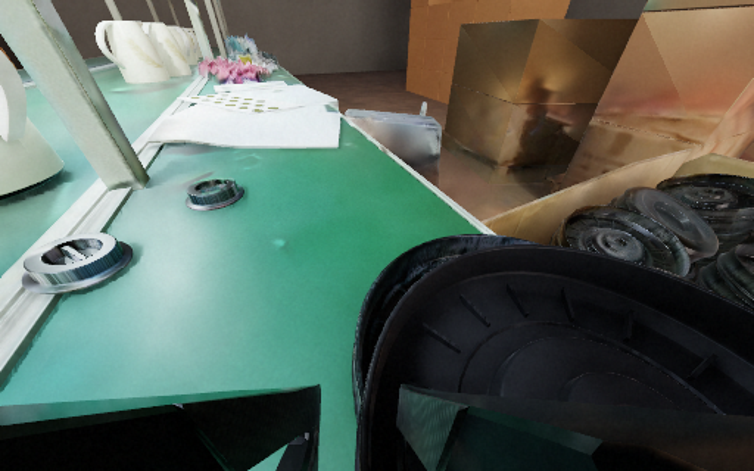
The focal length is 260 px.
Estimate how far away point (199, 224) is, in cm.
25.0
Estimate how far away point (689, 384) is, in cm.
8.5
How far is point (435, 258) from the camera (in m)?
0.161
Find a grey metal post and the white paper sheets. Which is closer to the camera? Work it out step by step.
Grey metal post: at (86, 119), depth ≈ 25.4 cm
White paper sheets: at (215, 131), depth ≈ 46.7 cm
Comparison: 25.4 < 46.7
Answer: grey metal post
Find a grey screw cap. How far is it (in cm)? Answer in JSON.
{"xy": [90, 267], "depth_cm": 18.3}
